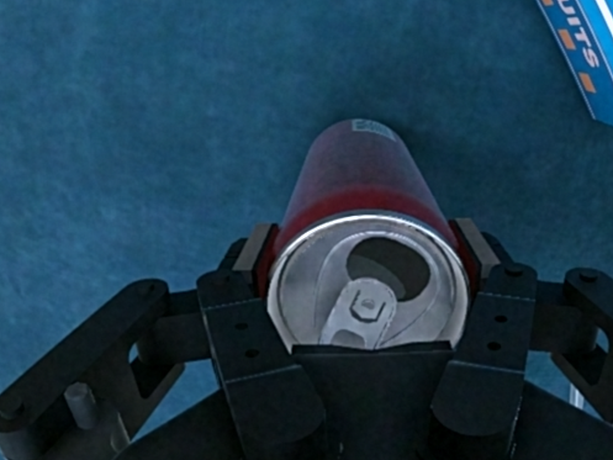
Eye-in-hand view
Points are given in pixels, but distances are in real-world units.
Next, the distance between point <540, 61> and point <533, 437>. Reply in plain English. -> The vector from point <540, 61> to point <533, 437> has a length of 23.4 cm.
Estimate depth: point <527, 12>. Reply in plain English. -> The estimated depth of point <527, 12> from the camera is 22.3 cm.
What distance separates point <553, 230> from point <585, 160>? Reply in plain English. -> Going straight from point <553, 230> to point <585, 160> covers 4.8 cm.
Tell me if point <359, 400> is farther away than point <540, 61>. Answer yes or no. -> No
Need the closer of point <585, 160> and point <4, 360> to the camera. Reply in plain English. -> Of the two, point <585, 160> and point <4, 360>, the one nearest the camera is point <585, 160>.
What's the distance between point <527, 12> and point <4, 360>? Reply in plain English. -> As the crow flies, point <527, 12> to point <4, 360> is 48.4 cm.
Please tell me the depth of point <553, 230> as seen from the camera. Reply in plain English. -> Judging by eye, point <553, 230> is 27.0 cm from the camera.
What distance separates point <533, 437> from the camera? Reply in plain English. -> Looking through the camera, point <533, 437> is about 6.1 cm away.
